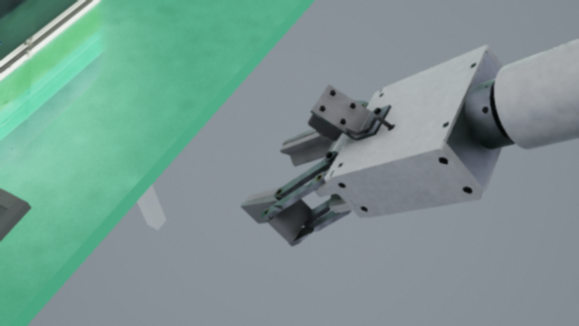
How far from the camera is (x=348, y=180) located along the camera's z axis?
334mm

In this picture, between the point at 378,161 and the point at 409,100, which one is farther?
the point at 409,100

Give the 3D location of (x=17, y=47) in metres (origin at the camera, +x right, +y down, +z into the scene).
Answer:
(-0.478, -0.203, 0.948)

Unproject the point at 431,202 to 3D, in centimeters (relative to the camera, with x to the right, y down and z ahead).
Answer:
(8.2, 2.3, 31.0)

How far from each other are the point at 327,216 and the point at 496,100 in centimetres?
14.8

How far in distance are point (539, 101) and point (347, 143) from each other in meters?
0.13

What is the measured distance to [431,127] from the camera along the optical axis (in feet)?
0.97

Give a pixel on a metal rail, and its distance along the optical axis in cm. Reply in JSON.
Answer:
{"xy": [9, 61], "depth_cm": 92.7}

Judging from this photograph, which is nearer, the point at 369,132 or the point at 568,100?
the point at 568,100

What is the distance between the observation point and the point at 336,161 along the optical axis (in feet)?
1.15

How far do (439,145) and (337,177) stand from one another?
3.10 inches

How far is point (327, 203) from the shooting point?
0.40m

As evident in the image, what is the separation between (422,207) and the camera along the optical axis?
12.51 inches

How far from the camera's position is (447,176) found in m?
0.29

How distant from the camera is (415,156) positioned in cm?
28.8

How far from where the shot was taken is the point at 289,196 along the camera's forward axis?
374mm

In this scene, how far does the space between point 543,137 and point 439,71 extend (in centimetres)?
9.2

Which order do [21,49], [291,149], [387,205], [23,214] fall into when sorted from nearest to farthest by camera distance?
1. [387,205]
2. [291,149]
3. [23,214]
4. [21,49]
